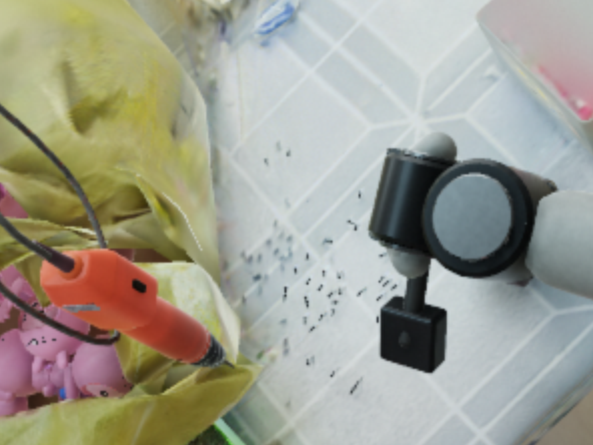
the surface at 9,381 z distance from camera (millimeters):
1014
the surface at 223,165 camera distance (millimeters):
1069
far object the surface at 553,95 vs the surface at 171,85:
surface at 171,85
